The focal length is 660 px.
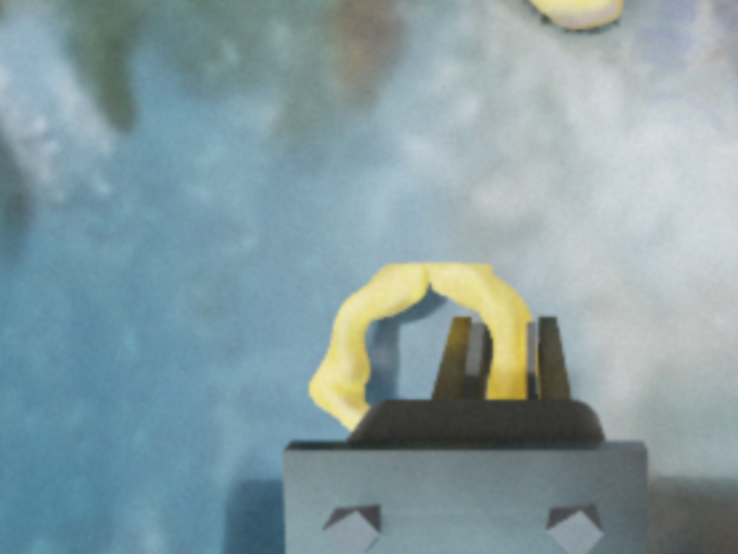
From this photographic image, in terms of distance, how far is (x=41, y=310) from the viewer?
0.220 meters

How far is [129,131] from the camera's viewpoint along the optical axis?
0.216 meters

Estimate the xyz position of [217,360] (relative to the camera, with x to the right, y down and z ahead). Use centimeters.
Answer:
(-3.8, 2.3, 20.7)

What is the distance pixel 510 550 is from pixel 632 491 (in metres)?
0.010

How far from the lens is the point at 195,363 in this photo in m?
0.208

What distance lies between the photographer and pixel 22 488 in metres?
0.219

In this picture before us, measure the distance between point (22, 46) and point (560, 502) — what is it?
22.6 cm

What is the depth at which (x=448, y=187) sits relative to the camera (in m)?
0.191

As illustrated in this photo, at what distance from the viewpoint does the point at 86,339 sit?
0.216m

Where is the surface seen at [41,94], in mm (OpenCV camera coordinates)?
(-90, -55, 223)

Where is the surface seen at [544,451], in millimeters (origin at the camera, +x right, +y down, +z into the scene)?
(14, 13, 48)

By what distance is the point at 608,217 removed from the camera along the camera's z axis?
0.179 meters

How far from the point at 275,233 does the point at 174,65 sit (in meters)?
0.059

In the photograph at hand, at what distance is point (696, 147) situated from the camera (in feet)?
0.569

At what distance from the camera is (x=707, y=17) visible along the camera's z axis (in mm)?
174

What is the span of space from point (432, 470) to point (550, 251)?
14.4 centimetres
